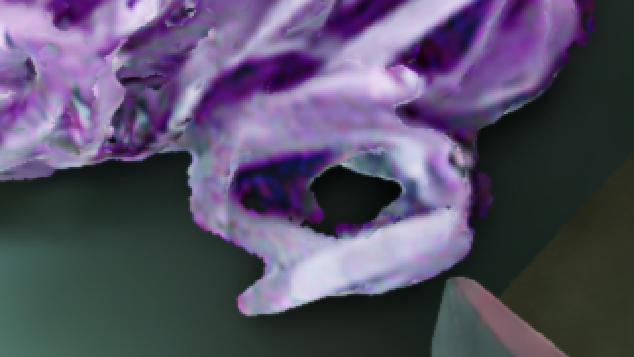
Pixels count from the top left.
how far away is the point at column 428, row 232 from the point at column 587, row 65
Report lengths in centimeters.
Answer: The distance from the point at column 587, row 65 to the point at column 428, row 232 is 5.5 cm.
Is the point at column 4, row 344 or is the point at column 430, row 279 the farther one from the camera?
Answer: Between the point at column 4, row 344 and the point at column 430, row 279, the more distant from the lens is the point at column 4, row 344.
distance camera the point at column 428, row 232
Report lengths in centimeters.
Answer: The depth of the point at column 428, row 232 is 19.4 cm.
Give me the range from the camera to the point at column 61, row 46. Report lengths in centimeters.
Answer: Relative to the camera, the point at column 61, row 46 sits at a depth of 17.9 cm.
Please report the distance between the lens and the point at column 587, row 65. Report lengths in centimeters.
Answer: The point at column 587, row 65 lies at roughly 19.3 cm from the camera.
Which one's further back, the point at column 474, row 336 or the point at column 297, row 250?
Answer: Between the point at column 474, row 336 and the point at column 297, row 250, the object deeper in the scene is the point at column 297, row 250.
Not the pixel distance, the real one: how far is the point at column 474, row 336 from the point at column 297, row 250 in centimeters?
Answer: The point at column 297, row 250 lies at a distance from the point at column 474, row 336 of about 11.7 cm.
